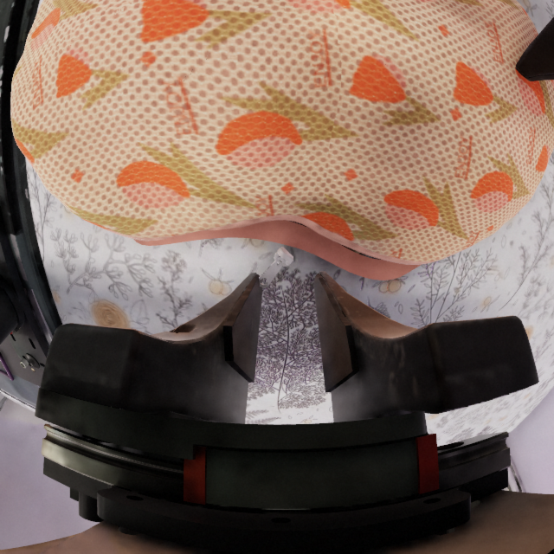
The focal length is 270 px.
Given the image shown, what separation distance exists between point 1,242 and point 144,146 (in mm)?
196

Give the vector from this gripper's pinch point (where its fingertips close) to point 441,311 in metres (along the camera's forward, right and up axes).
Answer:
(0.046, 0.125, -0.031)

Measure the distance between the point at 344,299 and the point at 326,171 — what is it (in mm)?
55

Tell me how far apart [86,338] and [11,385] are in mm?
522

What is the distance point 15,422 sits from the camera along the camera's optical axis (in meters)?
0.31

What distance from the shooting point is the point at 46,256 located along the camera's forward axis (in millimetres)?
170

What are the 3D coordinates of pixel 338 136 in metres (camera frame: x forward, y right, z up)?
(0.097, 0.024, 0.056)

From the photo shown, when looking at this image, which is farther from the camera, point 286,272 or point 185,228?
point 286,272

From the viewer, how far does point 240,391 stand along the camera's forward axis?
10.6cm

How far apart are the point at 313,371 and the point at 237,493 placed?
206 mm

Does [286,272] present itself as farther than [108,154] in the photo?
Yes

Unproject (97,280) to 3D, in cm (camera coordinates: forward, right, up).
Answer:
(17.9, -13.8, -0.2)

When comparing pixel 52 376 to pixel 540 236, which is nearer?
pixel 52 376

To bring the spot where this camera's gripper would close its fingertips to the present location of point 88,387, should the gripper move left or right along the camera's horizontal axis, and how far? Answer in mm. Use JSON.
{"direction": "left", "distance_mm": 33}

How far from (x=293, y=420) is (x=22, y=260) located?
30.8 cm

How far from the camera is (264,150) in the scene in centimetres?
9.9

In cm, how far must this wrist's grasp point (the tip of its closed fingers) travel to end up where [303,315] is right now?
5.9

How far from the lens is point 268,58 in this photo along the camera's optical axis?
0.239 ft

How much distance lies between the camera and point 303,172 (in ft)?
0.36

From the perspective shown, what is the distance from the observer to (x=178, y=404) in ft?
0.16

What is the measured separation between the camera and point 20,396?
30.1 centimetres

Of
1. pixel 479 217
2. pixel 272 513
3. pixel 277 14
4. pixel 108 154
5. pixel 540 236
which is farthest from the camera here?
pixel 540 236

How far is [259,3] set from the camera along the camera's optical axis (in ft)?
0.20

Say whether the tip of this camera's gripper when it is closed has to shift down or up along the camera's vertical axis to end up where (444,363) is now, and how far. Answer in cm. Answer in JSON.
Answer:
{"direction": "down", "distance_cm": 1.6}

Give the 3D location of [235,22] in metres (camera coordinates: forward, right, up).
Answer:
(0.063, -0.014, 0.086)

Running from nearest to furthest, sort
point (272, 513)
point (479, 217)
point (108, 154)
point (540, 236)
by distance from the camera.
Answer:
point (272, 513) → point (108, 154) → point (479, 217) → point (540, 236)

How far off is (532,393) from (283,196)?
0.49 m
